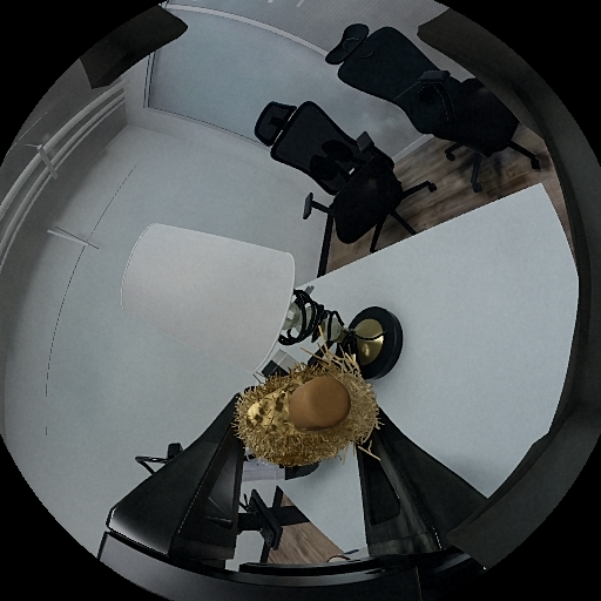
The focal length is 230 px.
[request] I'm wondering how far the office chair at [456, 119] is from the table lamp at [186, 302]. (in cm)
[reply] 132.8 cm
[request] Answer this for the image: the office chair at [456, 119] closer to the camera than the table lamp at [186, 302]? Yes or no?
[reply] no
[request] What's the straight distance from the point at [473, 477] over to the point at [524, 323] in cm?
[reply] 18.8 cm
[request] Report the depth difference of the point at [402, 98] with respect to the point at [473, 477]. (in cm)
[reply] 61.0 cm
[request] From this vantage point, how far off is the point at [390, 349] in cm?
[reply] 32.5 cm
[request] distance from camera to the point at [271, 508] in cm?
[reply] 48.5 cm
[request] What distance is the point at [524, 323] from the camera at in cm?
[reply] 16.8 cm
